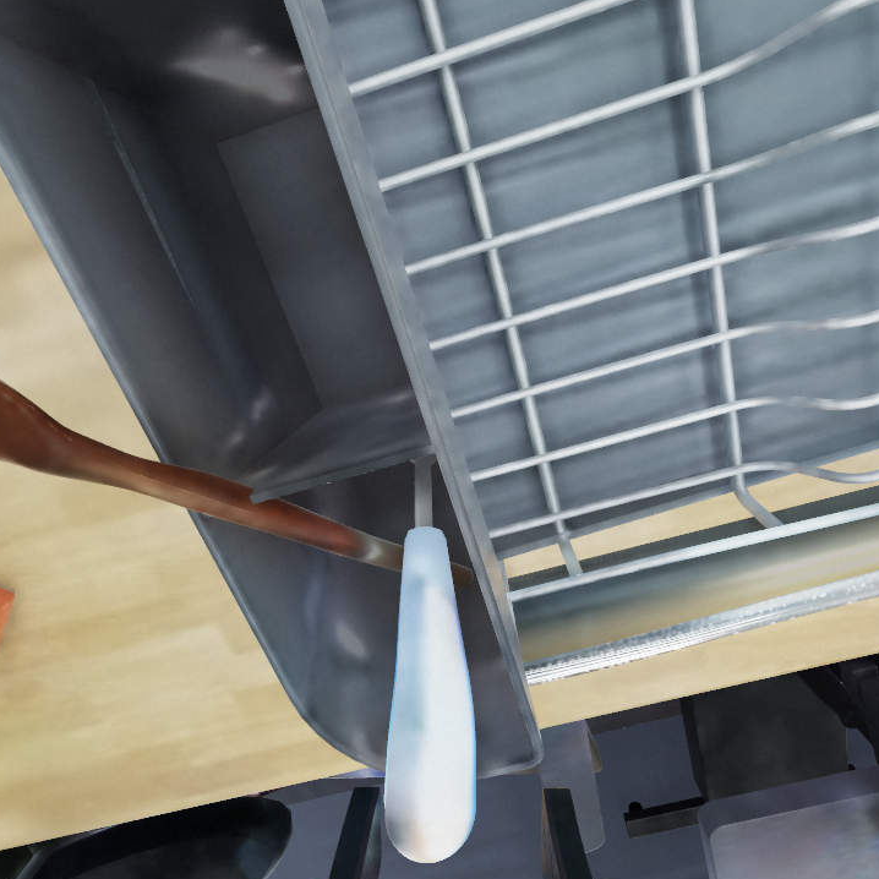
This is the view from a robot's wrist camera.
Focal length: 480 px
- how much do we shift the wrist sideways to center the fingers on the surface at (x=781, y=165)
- Around 0.128 metres to the right.
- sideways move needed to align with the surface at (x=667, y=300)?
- Close to 0.088 metres to the right.
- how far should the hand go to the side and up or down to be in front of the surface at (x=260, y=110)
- Translate 0.062 metres to the left and 0.199 metres up.
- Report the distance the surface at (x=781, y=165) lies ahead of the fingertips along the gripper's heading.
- About 0.085 metres along the axis.
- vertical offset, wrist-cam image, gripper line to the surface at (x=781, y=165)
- Estimate: 0.206 metres up.
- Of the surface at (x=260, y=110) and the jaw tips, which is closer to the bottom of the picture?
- The jaw tips are nearer the bottom of the picture than the surface at (x=260, y=110).
